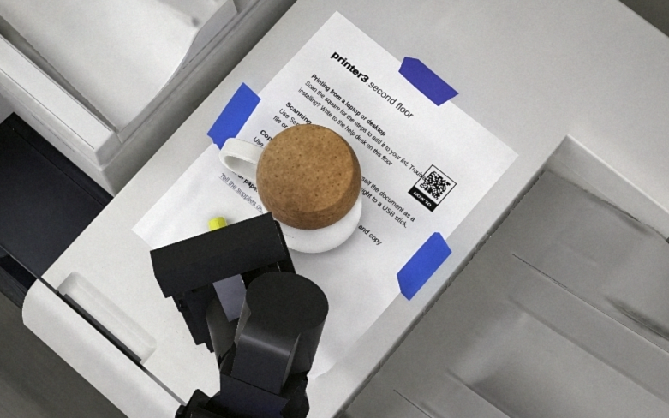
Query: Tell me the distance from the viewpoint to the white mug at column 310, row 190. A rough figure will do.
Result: Approximately 93 centimetres.
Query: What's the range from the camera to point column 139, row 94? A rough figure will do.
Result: It's about 103 centimetres away.
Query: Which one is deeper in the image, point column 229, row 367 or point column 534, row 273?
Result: Point column 534, row 273 is further.
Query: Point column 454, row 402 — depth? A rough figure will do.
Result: Point column 454, row 402 sits about 106 centimetres away.
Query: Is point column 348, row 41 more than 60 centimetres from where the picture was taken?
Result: yes
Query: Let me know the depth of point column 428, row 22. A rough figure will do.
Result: Close to 109 centimetres.
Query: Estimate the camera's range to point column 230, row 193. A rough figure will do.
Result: Maybe 105 centimetres.
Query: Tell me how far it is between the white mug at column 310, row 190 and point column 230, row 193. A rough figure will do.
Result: Close to 14 centimetres.
